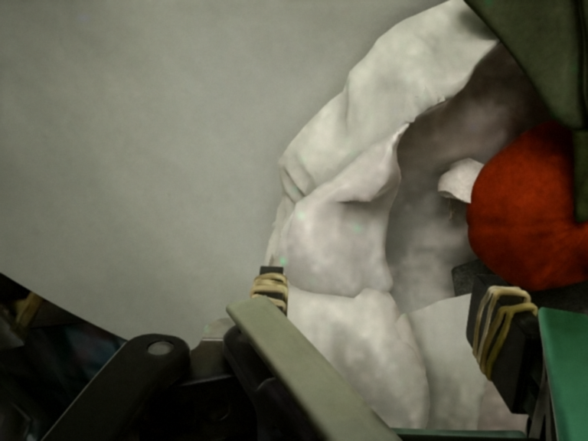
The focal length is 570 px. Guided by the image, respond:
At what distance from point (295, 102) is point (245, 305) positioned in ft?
0.579

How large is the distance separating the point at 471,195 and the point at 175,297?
230 mm

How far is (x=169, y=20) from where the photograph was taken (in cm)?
24.9

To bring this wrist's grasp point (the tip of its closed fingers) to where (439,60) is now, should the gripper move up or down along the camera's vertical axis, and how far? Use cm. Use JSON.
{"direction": "up", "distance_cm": 8.5}

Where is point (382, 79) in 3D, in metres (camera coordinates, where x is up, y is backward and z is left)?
(0.057, -0.228, -0.036)

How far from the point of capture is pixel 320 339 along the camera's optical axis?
230 mm

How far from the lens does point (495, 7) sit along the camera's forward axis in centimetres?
19.9

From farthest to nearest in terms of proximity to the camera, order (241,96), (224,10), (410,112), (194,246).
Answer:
1. (194,246)
2. (241,96)
3. (224,10)
4. (410,112)

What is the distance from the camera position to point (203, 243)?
361 mm

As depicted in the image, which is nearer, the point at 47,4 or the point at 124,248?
the point at 47,4

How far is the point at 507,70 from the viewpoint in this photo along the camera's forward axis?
0.245 meters

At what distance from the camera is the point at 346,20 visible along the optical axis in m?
0.244

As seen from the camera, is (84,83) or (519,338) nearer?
(519,338)

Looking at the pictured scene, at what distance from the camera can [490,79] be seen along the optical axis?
0.810ft

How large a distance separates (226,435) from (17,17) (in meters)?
0.219

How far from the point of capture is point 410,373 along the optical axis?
0.220 metres

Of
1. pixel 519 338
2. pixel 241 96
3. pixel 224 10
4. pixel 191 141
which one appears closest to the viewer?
pixel 519 338

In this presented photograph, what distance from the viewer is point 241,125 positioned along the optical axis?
0.949ft

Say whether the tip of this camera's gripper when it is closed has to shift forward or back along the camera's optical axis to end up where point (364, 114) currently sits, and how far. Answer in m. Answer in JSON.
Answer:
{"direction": "forward", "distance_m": 0.063}

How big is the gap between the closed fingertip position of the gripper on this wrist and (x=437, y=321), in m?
0.100

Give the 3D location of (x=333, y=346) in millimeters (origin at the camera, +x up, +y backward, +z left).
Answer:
(-51, -228, -16)

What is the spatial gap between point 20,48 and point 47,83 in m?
0.020

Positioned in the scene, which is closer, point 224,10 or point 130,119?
point 224,10

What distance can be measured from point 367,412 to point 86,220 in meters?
0.303

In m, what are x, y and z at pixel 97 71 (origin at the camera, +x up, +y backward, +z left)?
(0.071, -0.271, 0.094)

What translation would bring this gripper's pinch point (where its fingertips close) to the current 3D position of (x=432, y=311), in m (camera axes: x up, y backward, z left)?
(-0.019, -0.087, -0.039)

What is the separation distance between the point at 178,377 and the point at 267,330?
0.021 metres
